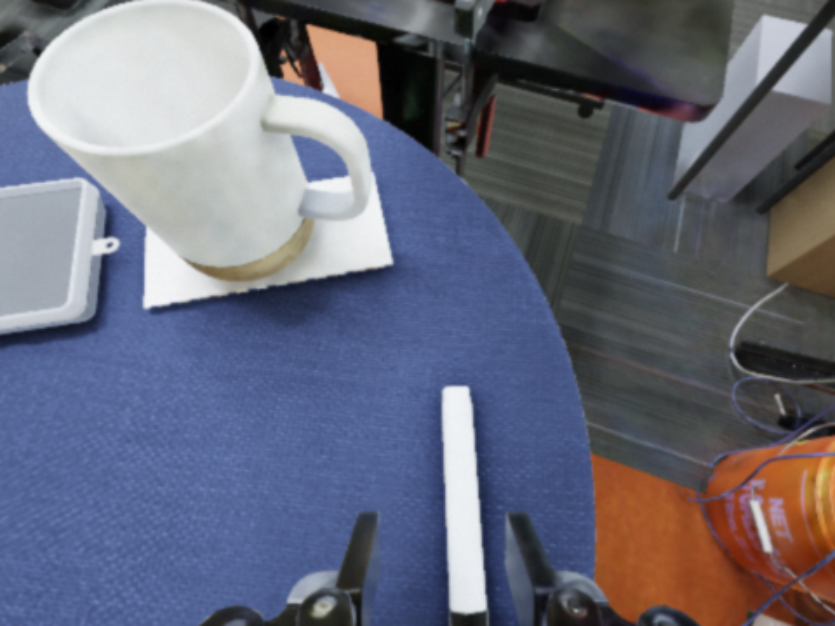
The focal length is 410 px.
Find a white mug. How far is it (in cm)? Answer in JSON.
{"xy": [223, 181], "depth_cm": 17.1}
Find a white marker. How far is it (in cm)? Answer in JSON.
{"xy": [463, 440], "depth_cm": 21.3}
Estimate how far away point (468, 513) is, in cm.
20.0
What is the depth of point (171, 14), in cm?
17.9
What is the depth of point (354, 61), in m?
1.386
